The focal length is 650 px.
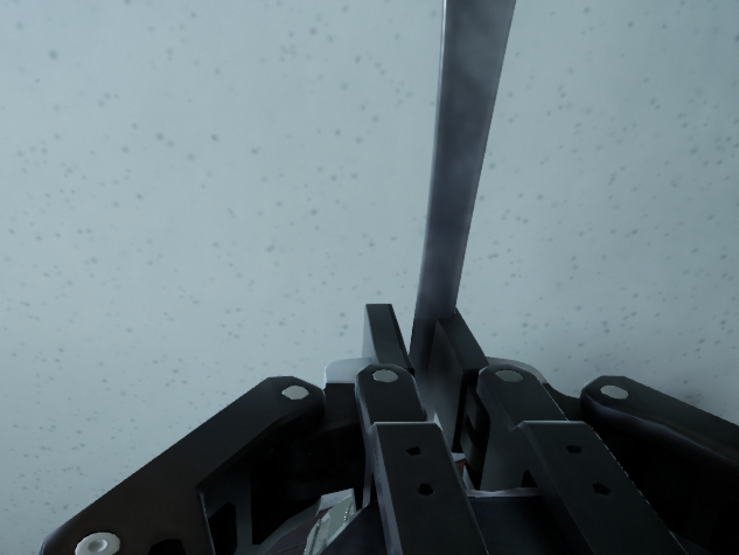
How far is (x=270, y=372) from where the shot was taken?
0.980 ft

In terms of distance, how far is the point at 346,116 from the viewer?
232 millimetres

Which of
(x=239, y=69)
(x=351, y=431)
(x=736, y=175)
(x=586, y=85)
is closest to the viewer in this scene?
(x=351, y=431)

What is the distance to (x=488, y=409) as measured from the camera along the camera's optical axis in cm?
12.4

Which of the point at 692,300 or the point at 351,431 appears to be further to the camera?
the point at 692,300

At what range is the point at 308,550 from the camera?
202mm

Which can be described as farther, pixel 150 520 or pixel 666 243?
pixel 666 243

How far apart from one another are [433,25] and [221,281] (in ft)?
0.41

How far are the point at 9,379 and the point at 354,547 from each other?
25.7cm

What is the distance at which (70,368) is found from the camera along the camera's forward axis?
0.929 ft

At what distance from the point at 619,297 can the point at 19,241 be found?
253 mm

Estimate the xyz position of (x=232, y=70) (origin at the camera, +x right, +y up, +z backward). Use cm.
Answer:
(-4.6, 6.9, -21.8)

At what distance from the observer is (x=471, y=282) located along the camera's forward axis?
282mm

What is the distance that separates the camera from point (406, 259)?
0.27 meters

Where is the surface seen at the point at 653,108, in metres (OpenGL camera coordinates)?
(0.099, 0.059, -0.246)

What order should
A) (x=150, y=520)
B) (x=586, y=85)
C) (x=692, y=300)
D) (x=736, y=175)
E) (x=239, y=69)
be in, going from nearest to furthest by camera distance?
1. (x=150, y=520)
2. (x=239, y=69)
3. (x=586, y=85)
4. (x=736, y=175)
5. (x=692, y=300)

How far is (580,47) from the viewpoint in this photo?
23.0 cm

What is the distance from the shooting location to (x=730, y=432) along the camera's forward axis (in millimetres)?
116

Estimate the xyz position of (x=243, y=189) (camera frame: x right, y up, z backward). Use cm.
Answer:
(-4.8, 3.3, -24.3)

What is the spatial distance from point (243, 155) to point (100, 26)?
6.2 cm

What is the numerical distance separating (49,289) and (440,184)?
189 mm

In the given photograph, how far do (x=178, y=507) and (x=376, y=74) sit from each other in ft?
0.57

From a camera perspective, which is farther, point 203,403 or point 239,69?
point 203,403
